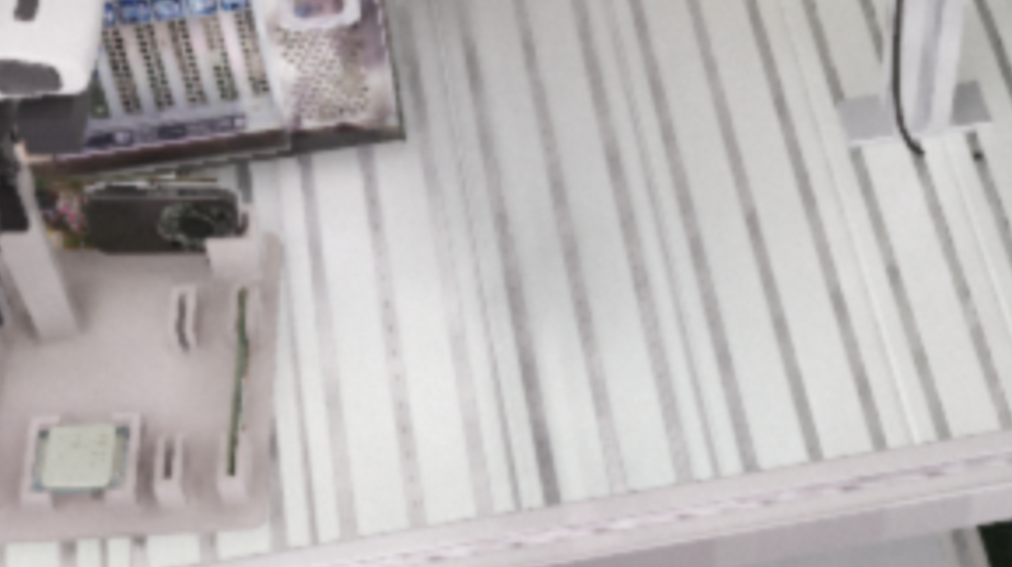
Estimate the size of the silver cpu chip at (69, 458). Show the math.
Real size: about 5.2 cm
Edges: (35, 458), (126, 458)
Size in the image = 126 - 35 = 91 px
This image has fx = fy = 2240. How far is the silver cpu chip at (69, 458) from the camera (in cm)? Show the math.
Depth = focal length * real size / size in the image = 2240 * 5.2 / 91 = 128.0 cm
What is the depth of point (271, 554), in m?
1.296
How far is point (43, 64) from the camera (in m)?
1.029
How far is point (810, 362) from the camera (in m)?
1.389
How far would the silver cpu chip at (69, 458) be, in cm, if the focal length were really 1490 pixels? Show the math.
Depth = focal length * real size / size in the image = 1490 * 5.2 / 91 = 85.1 cm
